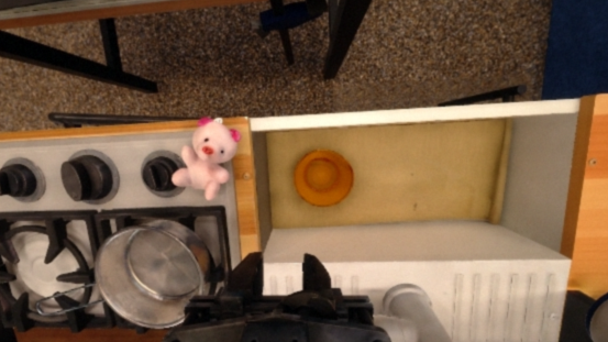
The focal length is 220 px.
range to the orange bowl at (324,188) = 0.324 metres
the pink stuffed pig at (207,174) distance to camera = 0.194 metres
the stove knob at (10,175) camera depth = 0.206 metres
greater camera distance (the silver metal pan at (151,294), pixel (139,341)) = pixel (139,341)
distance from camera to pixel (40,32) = 0.698 metres
